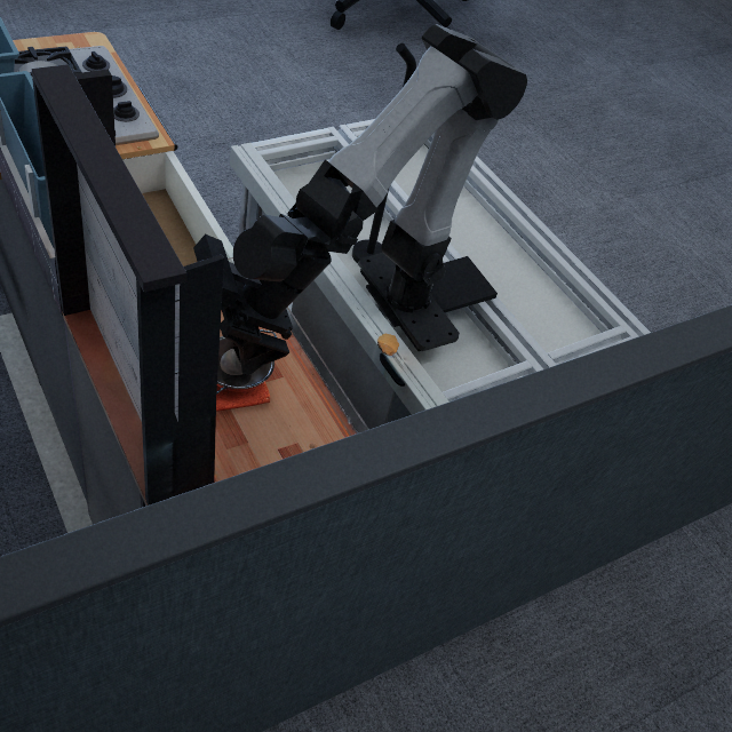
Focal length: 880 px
nearer of the spot at (x=427, y=528) and the spot at (x=559, y=246):
the spot at (x=427, y=528)
viewer distance to the spot at (x=56, y=263):
1152 mm
depth of the spot at (x=315, y=376):
1219 mm
nearer the camera, the spot at (x=286, y=665) or the spot at (x=730, y=569):
the spot at (x=286, y=665)
depth at the spot at (x=134, y=723):
1048 mm
